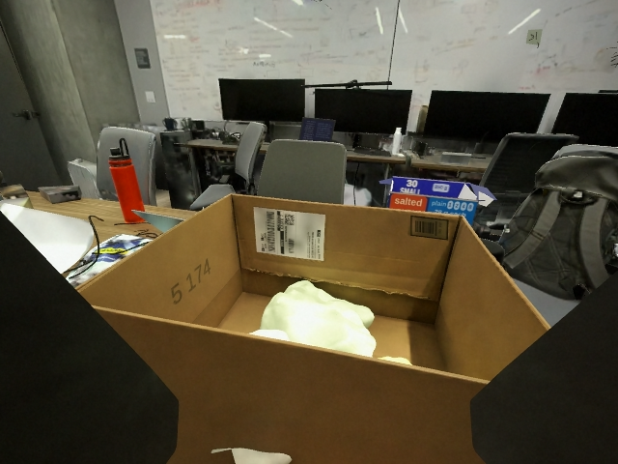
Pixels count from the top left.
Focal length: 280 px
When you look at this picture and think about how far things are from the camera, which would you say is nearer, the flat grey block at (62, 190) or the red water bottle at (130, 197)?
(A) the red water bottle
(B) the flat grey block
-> A
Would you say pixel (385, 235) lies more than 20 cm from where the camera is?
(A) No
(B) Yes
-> B
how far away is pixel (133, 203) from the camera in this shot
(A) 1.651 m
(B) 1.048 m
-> B
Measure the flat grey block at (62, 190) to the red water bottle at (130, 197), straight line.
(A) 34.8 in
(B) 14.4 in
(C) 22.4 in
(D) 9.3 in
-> C
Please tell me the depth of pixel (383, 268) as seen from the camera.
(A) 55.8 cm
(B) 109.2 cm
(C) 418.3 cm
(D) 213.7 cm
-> A
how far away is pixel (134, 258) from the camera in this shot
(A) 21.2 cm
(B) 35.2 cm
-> B
